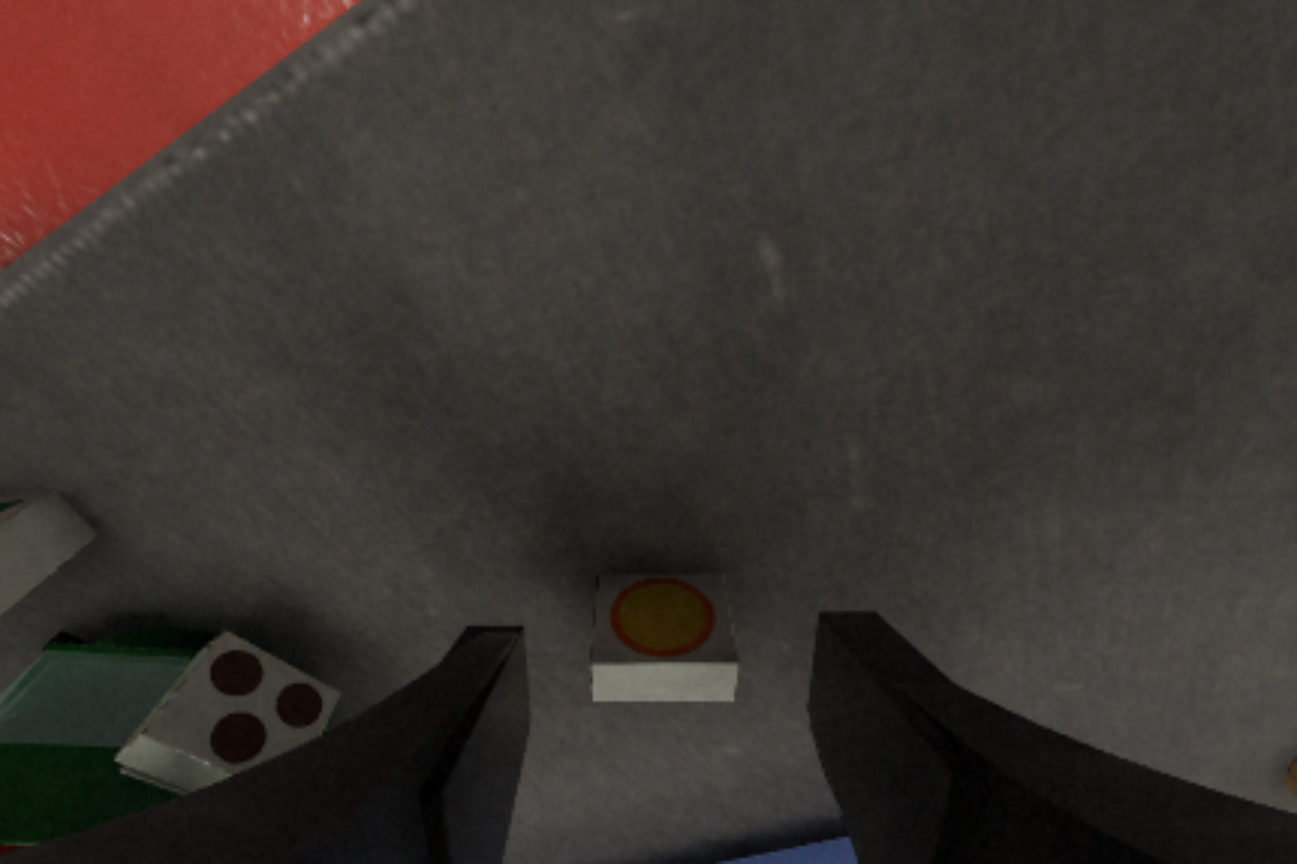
Query: Let's figure out how wide the white block @ column 657, row 645 is.
Result: 1.2 inches
Query: I'd like the distance from the camera to the white block @ column 657, row 645.
Result: 4.6 inches
